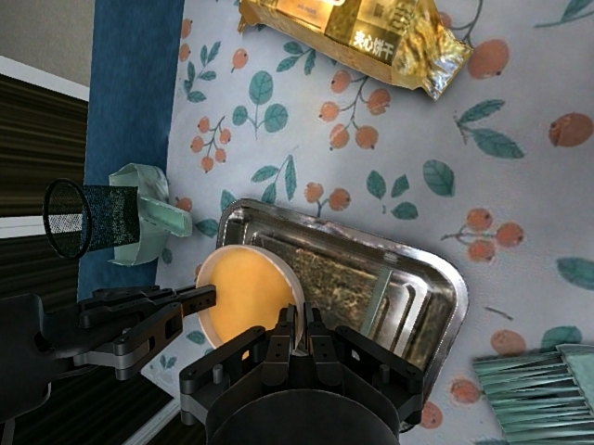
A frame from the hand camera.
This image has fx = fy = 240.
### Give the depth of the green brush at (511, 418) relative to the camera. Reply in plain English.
Approximately 20 cm.

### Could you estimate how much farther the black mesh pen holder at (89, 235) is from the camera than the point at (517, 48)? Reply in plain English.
About 7 cm.

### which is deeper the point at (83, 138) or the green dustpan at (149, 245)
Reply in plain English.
The point at (83, 138) is further away.

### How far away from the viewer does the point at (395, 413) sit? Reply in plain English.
Close to 10 cm.

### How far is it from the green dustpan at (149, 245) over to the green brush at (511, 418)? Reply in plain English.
About 42 cm.

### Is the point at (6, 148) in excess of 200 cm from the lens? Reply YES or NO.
NO.

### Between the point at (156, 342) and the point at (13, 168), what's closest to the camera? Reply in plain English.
The point at (156, 342) is closer to the camera.

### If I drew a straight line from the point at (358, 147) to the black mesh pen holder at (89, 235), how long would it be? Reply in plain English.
Somewhere around 30 cm.

